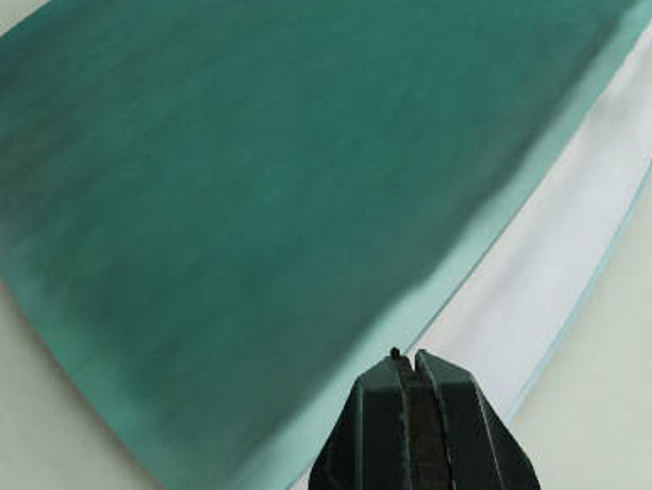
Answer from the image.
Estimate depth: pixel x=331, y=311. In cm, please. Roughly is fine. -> From the lens, pixel x=331, y=311 is about 13 centimeters away.
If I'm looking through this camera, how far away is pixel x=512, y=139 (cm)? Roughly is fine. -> From where the picture was taken, pixel x=512, y=139 is about 16 centimeters away.
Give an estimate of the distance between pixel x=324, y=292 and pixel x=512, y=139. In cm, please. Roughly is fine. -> distance from pixel x=324, y=292 to pixel x=512, y=139 is roughly 9 centimeters
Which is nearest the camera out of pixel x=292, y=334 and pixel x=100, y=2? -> Pixel x=292, y=334 and pixel x=100, y=2 differ in depth, and the closer of them is pixel x=292, y=334.
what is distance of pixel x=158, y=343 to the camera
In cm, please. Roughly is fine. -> The camera is separated from pixel x=158, y=343 by 13 centimeters.
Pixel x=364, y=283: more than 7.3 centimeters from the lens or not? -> Yes
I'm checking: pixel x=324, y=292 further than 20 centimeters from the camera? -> No
